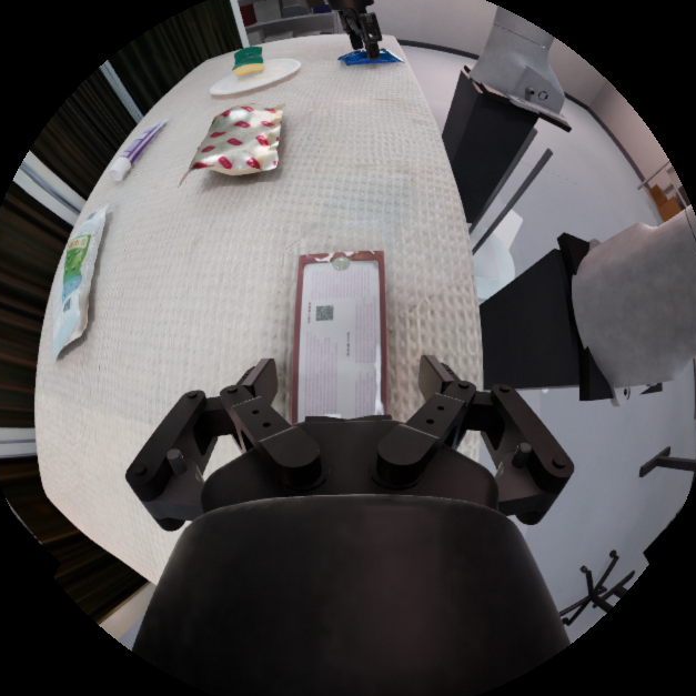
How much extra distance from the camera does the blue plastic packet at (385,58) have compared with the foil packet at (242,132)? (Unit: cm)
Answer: 7.0cm
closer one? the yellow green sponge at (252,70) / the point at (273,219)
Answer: The point at (273,219)
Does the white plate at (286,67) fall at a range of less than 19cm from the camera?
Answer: No
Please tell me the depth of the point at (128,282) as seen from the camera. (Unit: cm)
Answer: 19.6cm
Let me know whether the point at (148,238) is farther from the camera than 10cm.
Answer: Yes
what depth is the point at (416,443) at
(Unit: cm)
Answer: 6.1cm
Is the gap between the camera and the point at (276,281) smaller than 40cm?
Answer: Yes
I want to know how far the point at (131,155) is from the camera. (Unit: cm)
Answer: 21.9cm
